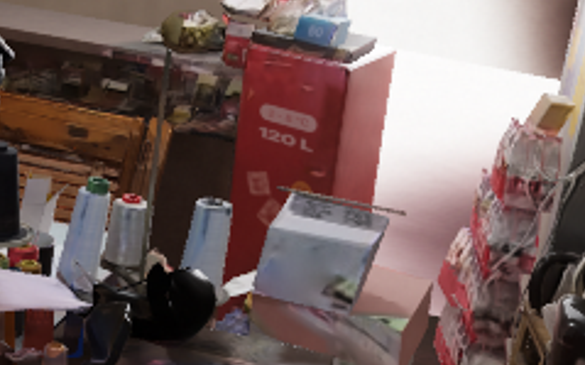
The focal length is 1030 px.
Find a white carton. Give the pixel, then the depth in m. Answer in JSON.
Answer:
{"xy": [309, 270], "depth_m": 1.815}

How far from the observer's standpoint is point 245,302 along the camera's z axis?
3001 millimetres

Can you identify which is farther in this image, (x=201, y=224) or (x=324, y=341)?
(x=324, y=341)

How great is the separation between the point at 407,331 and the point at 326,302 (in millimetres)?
153

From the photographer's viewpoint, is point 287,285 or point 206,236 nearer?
point 206,236

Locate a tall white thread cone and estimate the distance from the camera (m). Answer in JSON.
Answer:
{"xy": [219, 214], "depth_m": 1.634}

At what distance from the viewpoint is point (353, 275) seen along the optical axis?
1.794m

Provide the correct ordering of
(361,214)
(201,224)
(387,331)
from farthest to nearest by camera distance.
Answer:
1. (361,214)
2. (387,331)
3. (201,224)

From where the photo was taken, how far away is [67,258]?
1609mm

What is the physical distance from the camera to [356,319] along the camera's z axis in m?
1.808

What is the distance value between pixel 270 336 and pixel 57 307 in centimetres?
56.4

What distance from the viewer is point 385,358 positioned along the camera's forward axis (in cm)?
180.2

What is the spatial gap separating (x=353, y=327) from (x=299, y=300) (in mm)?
107

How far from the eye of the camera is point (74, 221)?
1.598 m

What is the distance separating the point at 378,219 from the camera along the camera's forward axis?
1.889 meters

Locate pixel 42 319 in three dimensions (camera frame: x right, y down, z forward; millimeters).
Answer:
(-376, 207, 1558)

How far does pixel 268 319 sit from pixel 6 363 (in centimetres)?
61.4

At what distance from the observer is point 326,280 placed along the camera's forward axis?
180.9 centimetres

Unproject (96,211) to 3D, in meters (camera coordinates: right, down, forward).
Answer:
(-0.300, 0.045, 1.590)
